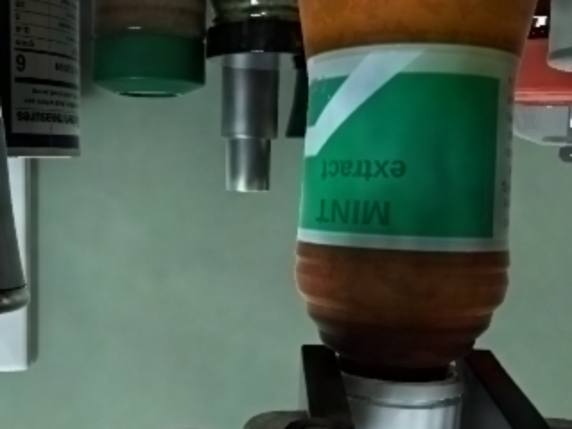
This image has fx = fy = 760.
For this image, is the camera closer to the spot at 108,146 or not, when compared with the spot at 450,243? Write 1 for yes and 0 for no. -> 0
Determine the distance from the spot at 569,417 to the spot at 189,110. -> 11.8 inches.
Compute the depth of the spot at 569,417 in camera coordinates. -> 19.0 inches.
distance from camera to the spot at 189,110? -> 15.5 inches.
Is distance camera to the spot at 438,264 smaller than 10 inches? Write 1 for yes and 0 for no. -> 1
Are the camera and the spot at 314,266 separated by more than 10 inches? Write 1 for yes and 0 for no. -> 0
